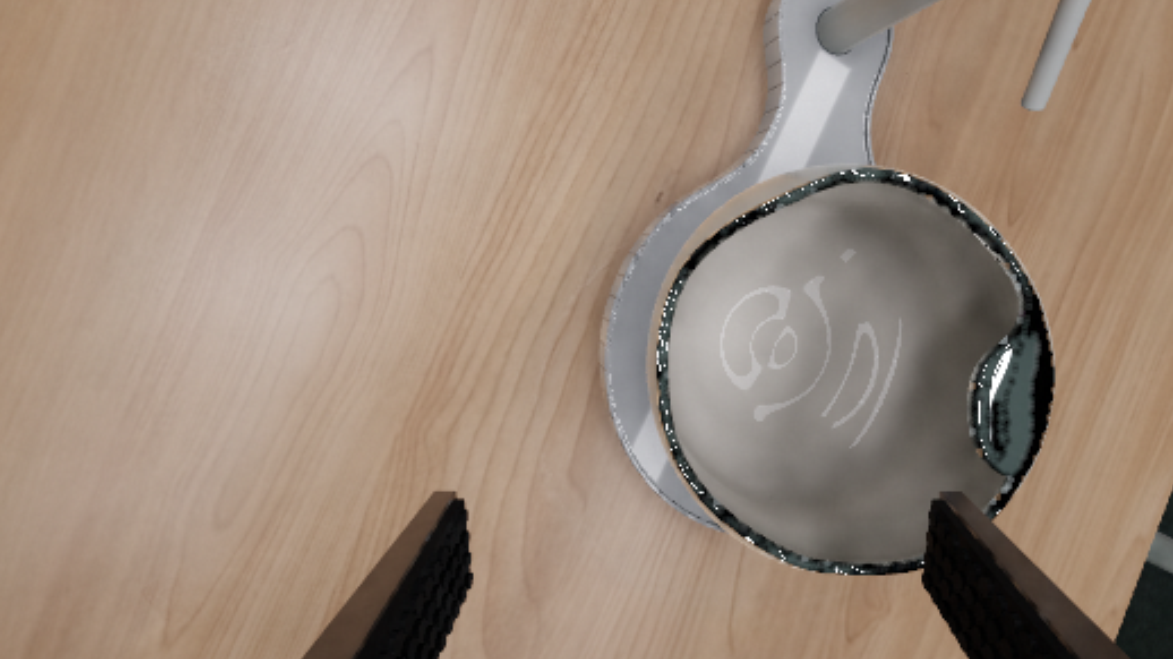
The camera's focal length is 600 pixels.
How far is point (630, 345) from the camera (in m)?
0.250
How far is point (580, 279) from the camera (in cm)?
25.6
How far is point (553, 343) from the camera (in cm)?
25.6
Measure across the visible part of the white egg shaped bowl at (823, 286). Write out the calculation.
Real span ~ 13.2 cm
Edges: (851, 163), (851, 575)
Span in the image = 575 - 163 = 412 px
